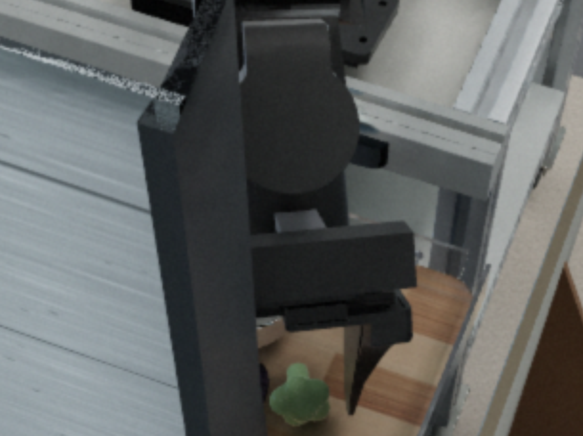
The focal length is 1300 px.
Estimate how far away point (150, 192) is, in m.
0.378
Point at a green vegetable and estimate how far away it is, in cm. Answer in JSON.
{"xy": [297, 410], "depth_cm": 72.4}
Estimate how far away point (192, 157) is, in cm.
37.9
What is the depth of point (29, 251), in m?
0.448
